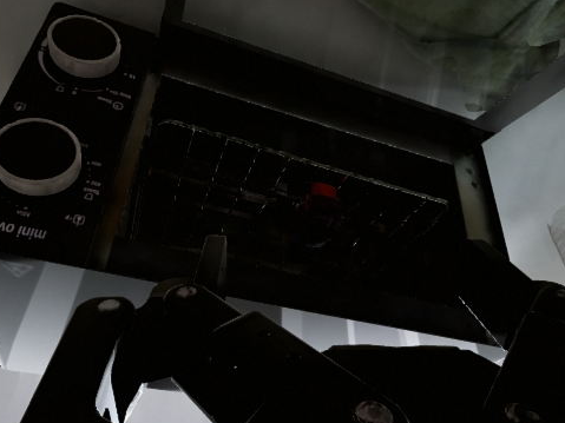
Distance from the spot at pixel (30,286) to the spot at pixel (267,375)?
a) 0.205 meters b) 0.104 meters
a)
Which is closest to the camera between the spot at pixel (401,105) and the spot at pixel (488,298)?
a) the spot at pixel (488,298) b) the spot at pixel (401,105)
a)
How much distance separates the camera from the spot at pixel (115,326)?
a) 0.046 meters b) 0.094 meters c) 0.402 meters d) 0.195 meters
b)
